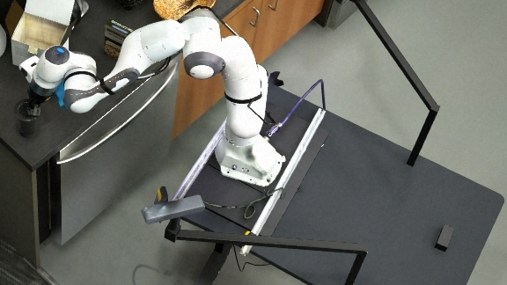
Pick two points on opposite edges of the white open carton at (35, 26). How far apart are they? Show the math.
True size ≈ 20.8 cm
Endpoints: (5, 17), (68, 36)
Size in pixels = sqrt((68 - 5)^2 + (36 - 17)^2) = 66 px
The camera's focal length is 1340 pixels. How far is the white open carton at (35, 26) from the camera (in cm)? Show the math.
Distance from the camera = focal length * true size / size in pixels = 1340 * 20.8 / 66 = 422.3 cm
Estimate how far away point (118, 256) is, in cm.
506.6
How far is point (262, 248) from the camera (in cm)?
428.1
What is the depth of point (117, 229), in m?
5.123
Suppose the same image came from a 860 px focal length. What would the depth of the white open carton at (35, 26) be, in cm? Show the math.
Distance from the camera = focal length * true size / size in pixels = 860 * 20.8 / 66 = 271.0 cm
